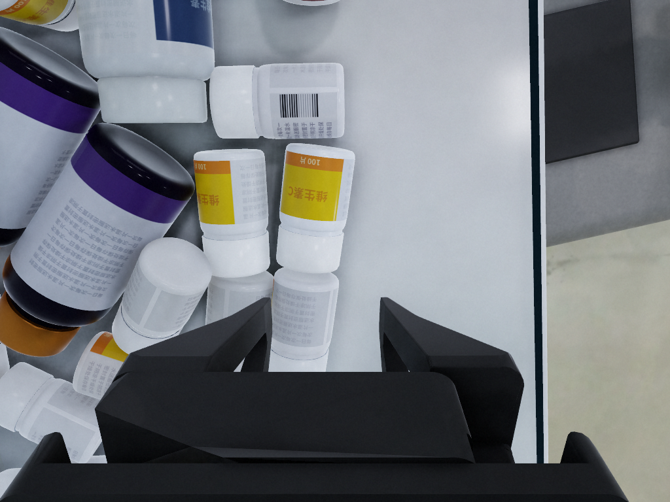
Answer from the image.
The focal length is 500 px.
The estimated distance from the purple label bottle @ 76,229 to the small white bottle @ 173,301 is 5 centimeters.
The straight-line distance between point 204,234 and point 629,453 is 120 centimeters.
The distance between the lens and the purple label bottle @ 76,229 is 19 centimeters.
